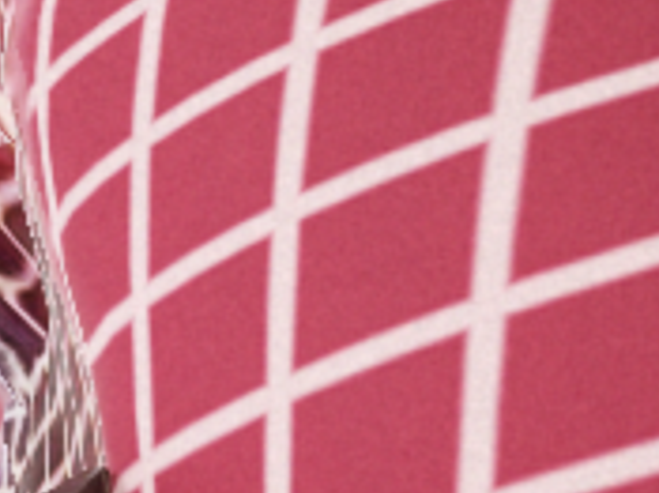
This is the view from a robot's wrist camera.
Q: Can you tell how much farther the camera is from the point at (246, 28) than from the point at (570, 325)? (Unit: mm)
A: 27
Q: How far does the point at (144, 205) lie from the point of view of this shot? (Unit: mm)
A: 128
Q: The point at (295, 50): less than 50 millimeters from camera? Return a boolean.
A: False
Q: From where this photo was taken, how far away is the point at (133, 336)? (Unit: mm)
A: 126
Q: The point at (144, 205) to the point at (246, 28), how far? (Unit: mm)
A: 26
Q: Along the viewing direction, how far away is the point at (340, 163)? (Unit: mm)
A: 116
